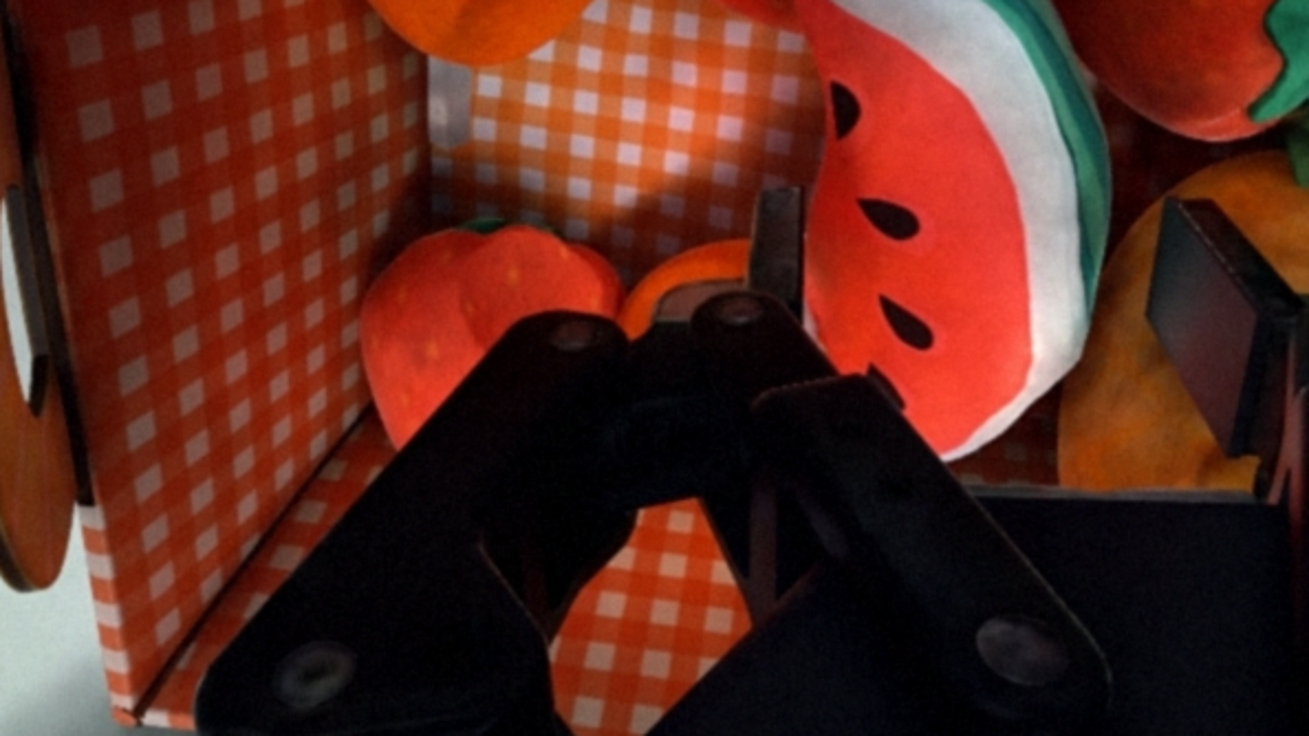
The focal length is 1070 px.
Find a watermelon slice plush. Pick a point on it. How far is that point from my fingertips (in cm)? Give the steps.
Where the fingertips would meet: at (973, 239), depth ~ 17.1 cm
Watermelon slice plush: at (957, 254), depth ~ 17.9 cm
Forward = object depth - fingertip depth = 17.9 - 17.1 = 0.8 cm
Right of the fingertips ~ -0.1 cm
Down from the fingertips ~ 0.3 cm
Total distance = sqrt(forward**2 + right**2 + down**2) = sqrt(0.8**2 + (-0.1)**2 + 0.3**2) = 0.9 cm
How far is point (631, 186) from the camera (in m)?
0.239
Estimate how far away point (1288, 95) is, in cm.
17.8
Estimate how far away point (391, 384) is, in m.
0.206
